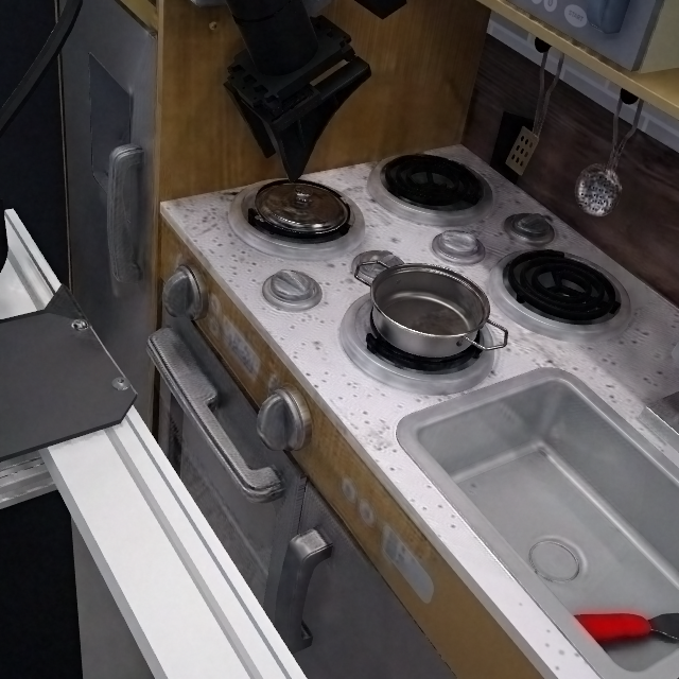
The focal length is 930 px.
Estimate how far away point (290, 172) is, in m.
0.83
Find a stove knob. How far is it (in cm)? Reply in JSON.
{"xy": [528, 228], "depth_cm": 94.8}
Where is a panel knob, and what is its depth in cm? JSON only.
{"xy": [175, 293], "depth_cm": 88.0}
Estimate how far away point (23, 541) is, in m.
0.75
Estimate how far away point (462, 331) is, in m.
0.78
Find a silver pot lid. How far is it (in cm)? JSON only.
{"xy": [319, 207], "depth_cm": 89.3}
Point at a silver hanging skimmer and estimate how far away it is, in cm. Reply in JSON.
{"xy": [612, 174], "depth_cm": 85.1}
